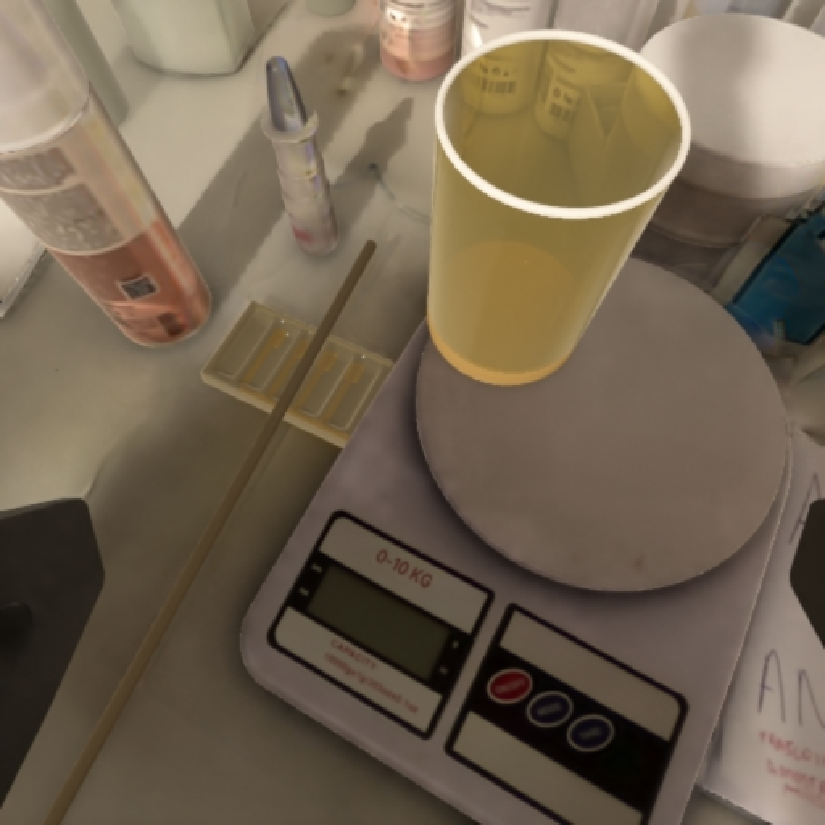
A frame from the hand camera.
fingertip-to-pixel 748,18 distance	29 centimeters.
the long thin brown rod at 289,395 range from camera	25 centimeters.
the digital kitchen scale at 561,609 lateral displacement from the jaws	Right 5 centimeters.
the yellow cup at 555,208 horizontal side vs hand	Right.
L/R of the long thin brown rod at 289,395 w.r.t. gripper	Left.
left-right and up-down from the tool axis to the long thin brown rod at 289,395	Left 6 centimeters, down 4 centimeters.
